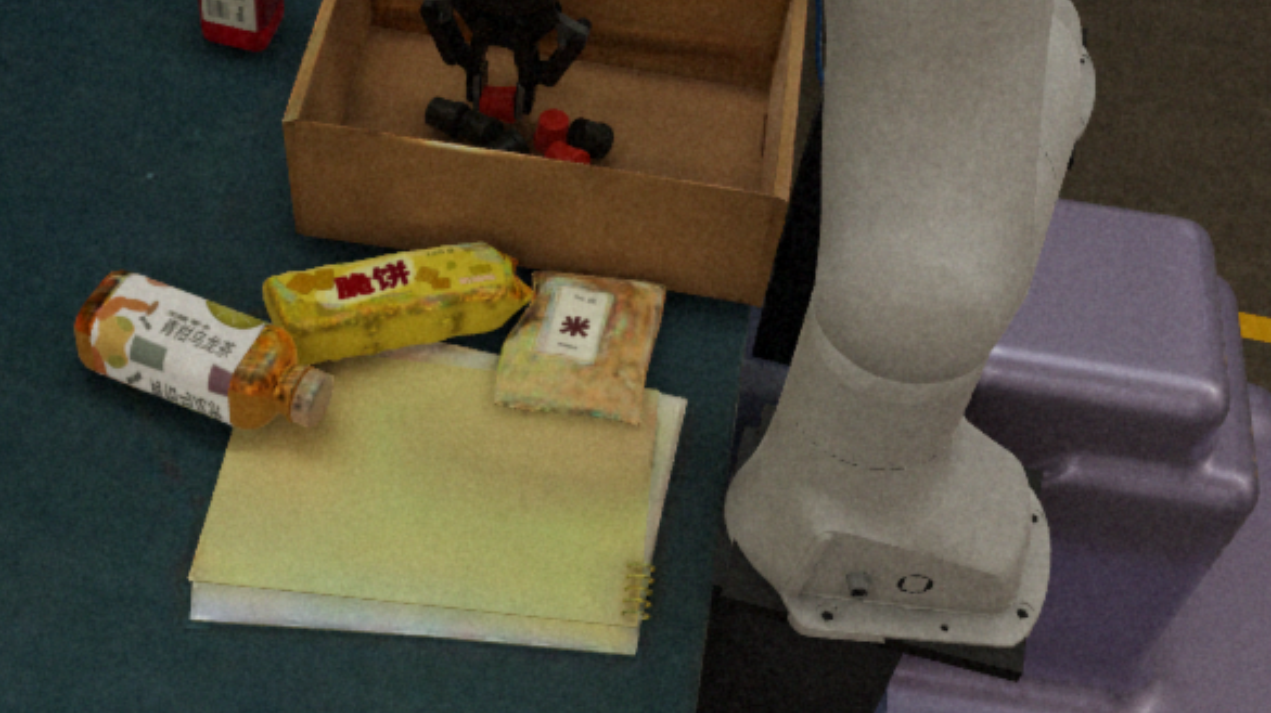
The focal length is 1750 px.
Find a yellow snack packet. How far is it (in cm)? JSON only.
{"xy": [400, 282], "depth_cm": 125.5}
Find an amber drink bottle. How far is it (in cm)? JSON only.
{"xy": [259, 354], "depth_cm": 118.8}
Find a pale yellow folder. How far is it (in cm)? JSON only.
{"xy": [421, 516], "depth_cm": 119.2}
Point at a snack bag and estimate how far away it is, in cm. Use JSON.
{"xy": [586, 347], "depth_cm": 126.6}
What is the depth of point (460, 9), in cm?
133.8
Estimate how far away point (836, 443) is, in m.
1.062
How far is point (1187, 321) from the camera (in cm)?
131.5
